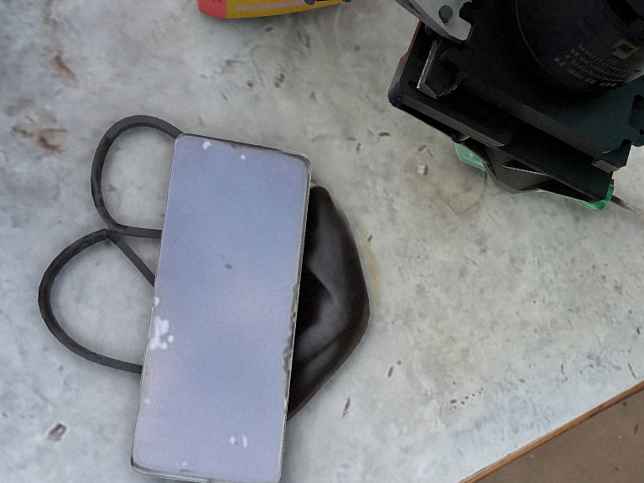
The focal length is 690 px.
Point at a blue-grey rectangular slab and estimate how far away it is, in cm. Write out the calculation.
Location: (249, 283)
Opposite edges: (151, 302), (295, 319)
Span in the image = sqrt((295 - 151)**2 + (319 - 302)**2) = 145 px
Real span ~ 7.1 cm
Depth = focal length * real span / span in the image = 690 * 7.1 / 145 = 33.8 cm
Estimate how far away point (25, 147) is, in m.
0.360
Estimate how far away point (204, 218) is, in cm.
34.9
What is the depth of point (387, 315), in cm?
37.3
